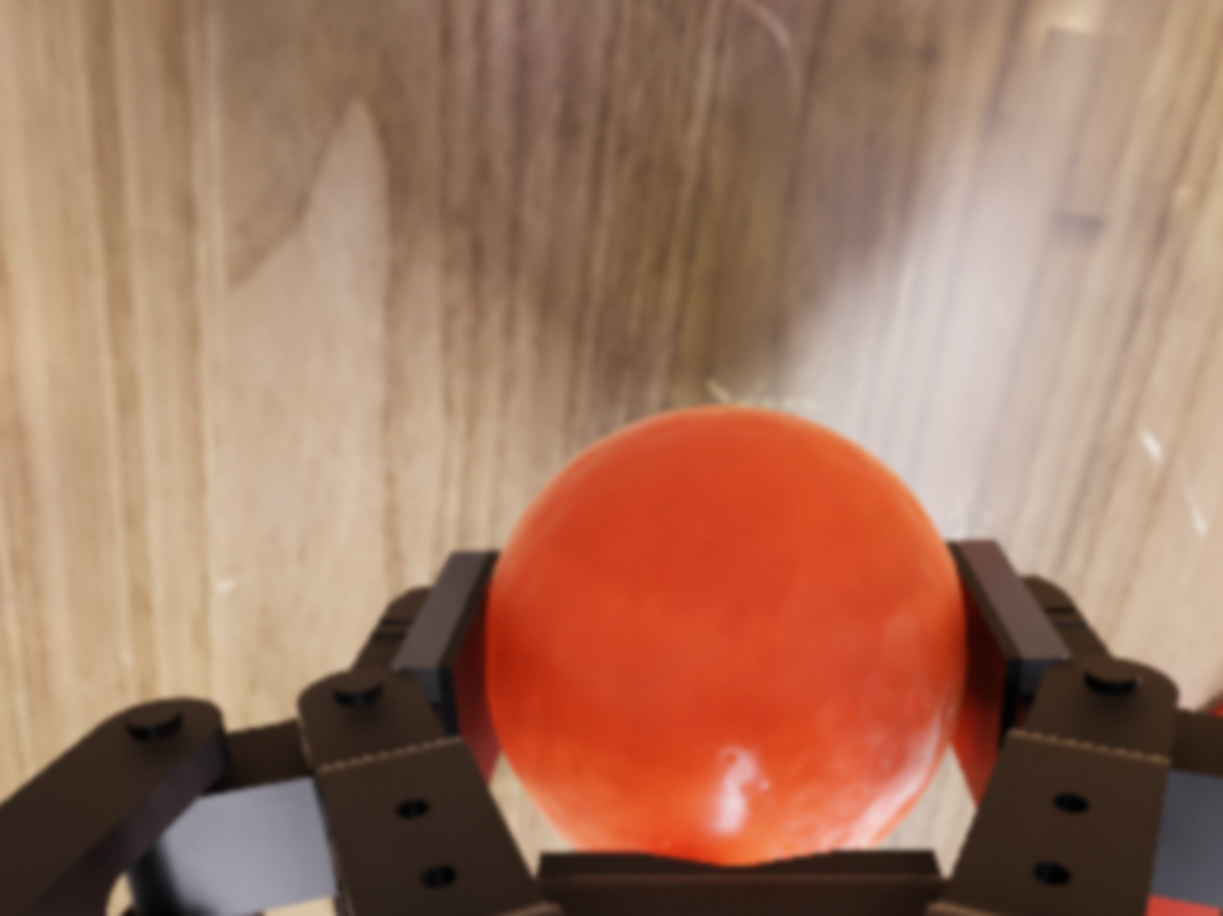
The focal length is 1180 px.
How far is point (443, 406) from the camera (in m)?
0.212
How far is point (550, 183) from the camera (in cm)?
19.4
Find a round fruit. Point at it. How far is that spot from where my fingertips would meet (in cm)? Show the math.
Where the fingertips would meet: pixel (721, 620), depth ≈ 15.6 cm
Round fruit: pixel (791, 578), depth ≈ 11.8 cm
Ahead = object depth - fingertip depth = 11.8 - 15.6 = -3.8 cm
Right of the fingertips ≈ 0.4 cm
Down from the fingertips ≈ -0.4 cm
Distance = √(ahead² + right² + down²) = √((-3.8)² + 0.4² + (-0.4)²) = 3.8 cm
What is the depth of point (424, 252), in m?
0.200
